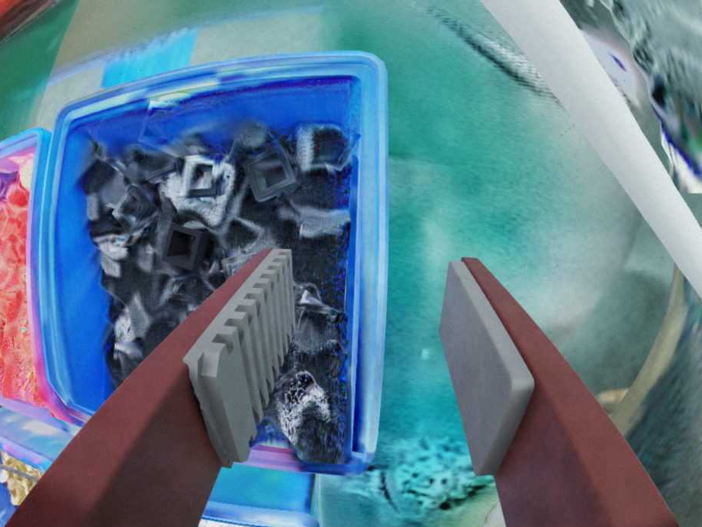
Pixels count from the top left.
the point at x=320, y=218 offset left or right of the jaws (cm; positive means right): -1.5
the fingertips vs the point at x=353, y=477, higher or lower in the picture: higher
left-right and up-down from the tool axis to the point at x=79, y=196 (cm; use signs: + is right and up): -10.7, 2.4
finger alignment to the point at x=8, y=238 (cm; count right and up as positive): -18.1, 1.0
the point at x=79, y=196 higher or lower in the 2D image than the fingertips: higher
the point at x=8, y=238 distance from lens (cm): 11.1
